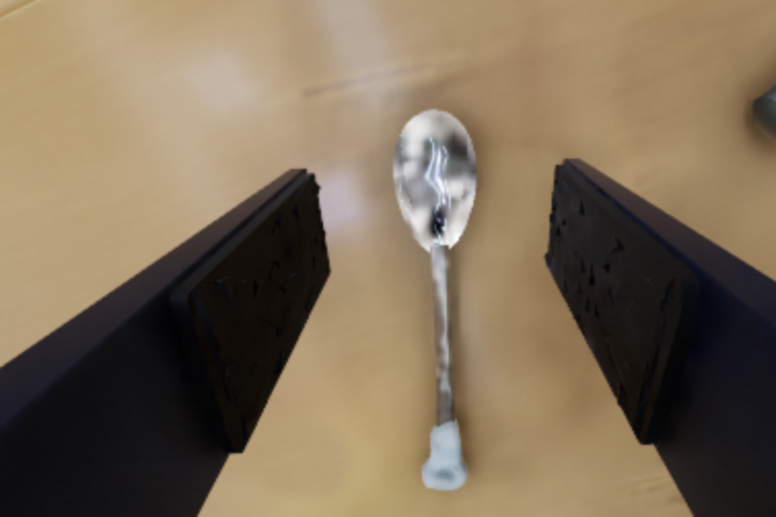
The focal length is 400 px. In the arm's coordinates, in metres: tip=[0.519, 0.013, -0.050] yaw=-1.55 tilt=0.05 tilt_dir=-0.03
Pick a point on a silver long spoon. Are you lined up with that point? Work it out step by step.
Silver long spoon: at (427, 157)
Spot straight below the gripper: (436, 184)
Offset right in the picture ~ -0.002 m
Offset up in the picture ~ 0.009 m
Picture right, in the arm's axes = (cos(yaw), sin(yaw)) = (cos(-1.55), sin(-1.55)) = (0.021, -1.000)
Picture up, in the arm's axes = (-sin(yaw), cos(yaw)) = (1.000, 0.021)
Move = offset right * picture right + offset up * picture up = -0.002 * (0.021, -1.000) + 0.009 * (1.000, 0.021) = (0.009, 0.002) m
Target = tip + move = (0.519, 0.013) + (0.009, 0.002) = (0.528, 0.015) m
Distance to move = sqrt(0.009**2 + 0.002**2) = 0.009 m
Lined up (within 0.02 m)? 0.009 < 0.02, so yes
